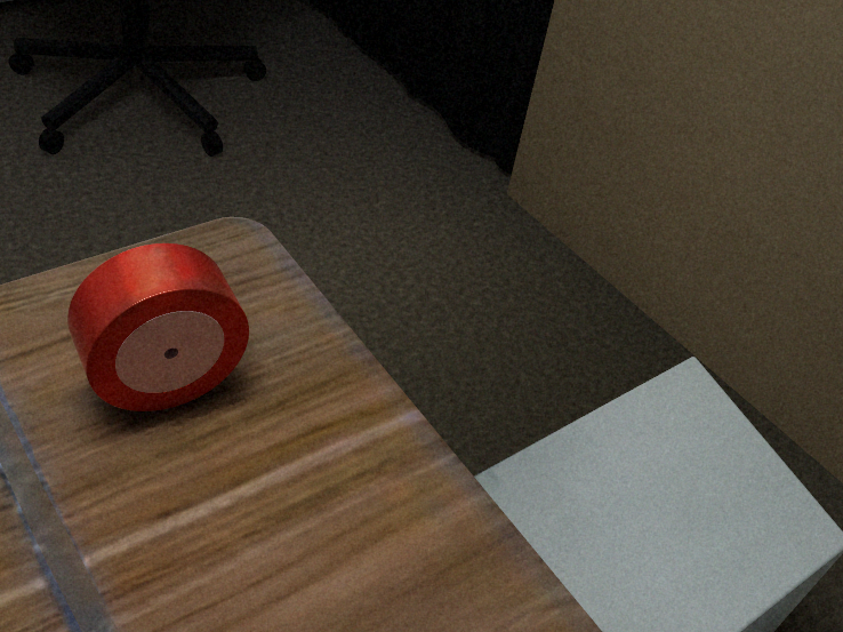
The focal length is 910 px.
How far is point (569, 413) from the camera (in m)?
1.74
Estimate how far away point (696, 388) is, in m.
1.37
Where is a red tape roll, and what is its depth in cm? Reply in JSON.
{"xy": [134, 353], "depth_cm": 49.0}
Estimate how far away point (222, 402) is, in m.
0.54
